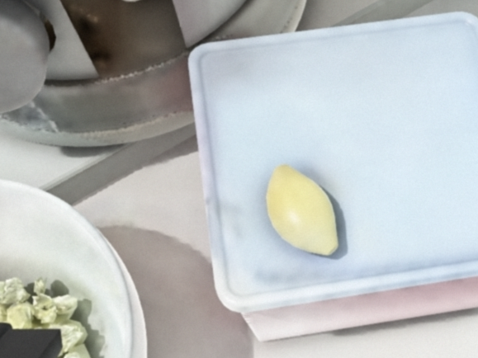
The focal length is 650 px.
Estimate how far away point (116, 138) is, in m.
0.28
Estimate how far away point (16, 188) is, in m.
0.23
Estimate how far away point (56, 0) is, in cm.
22.5
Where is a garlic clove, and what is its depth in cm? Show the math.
Location: (308, 231)
Endpoints: (270, 181), (336, 248)
Size in pixels = sqrt((336 - 270)^2 + (248 - 181)^2) = 94 px
Real size ≈ 3.0 cm
Distance = focal length * real size / size in pixels = 650 * 3.0 / 94 = 20.7 cm
